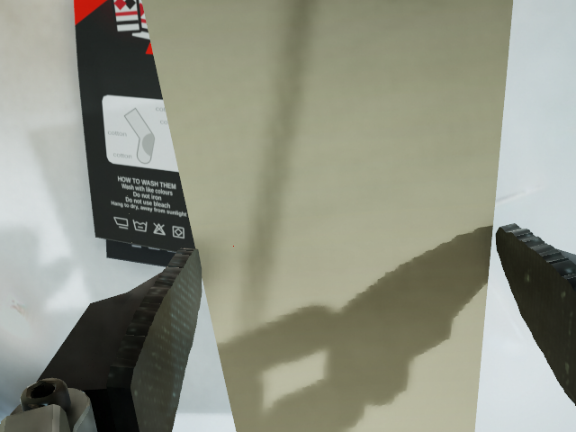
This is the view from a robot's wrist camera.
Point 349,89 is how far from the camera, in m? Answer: It's roughly 0.116 m from the lens.
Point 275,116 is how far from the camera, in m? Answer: It's roughly 0.118 m from the lens.
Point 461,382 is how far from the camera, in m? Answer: It's roughly 0.156 m from the lens.
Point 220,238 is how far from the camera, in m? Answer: It's roughly 0.133 m from the lens.
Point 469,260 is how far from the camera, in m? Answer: It's roughly 0.136 m from the lens.
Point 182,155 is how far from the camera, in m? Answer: It's roughly 0.122 m from the lens.
